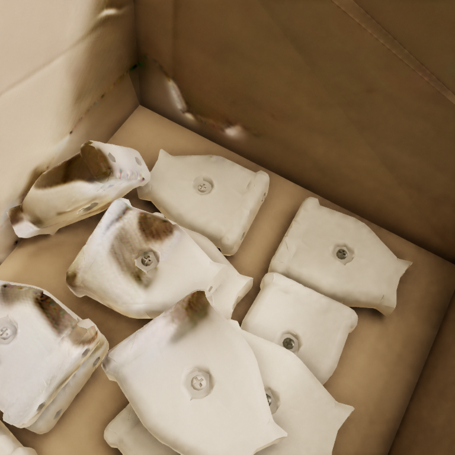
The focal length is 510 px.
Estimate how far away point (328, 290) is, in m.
0.182
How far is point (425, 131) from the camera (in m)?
0.165
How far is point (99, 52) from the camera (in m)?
0.196
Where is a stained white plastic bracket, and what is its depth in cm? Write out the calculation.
Position in the image: (176, 363)
Edge pixels: (147, 429), (254, 353)
Span in the image = √((254 − 147)² + (429 − 353)²) = 131 px
True span ≈ 3.4 cm
Distance = focal length × true span / span in the image = 510 × 3.4 / 131 = 13.2 cm
